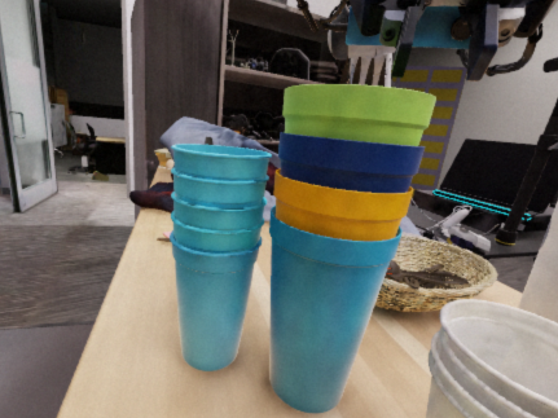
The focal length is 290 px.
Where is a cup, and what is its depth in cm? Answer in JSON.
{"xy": [531, 377], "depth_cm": 16.9}
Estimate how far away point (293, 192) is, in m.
0.176
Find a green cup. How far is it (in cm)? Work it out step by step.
Pixel: (351, 105)
Edges: (283, 105), (429, 119)
Apparent size = sqrt((429 - 283)^2 + (119 - 105)^2) = 147 px
Physical size: about 8.1 cm
Distance = focal length * physical size / apparent size = 290 * 8.1 / 147 = 16.0 cm
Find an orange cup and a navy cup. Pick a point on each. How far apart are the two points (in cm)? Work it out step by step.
Orange cup: at (311, 215), depth: about 17.3 cm
Navy cup: at (348, 157), depth: about 15.4 cm
Offset across the image: about 3.5 cm
Depth offset = 17.3 - 15.4 = 1.9 cm
Distance = sqrt(offset across the image^2 + depth offset^2) = sqrt(3.5^2 + 1.9^2) = 4.0 cm
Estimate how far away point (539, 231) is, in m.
1.241
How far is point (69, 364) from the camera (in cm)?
141.5
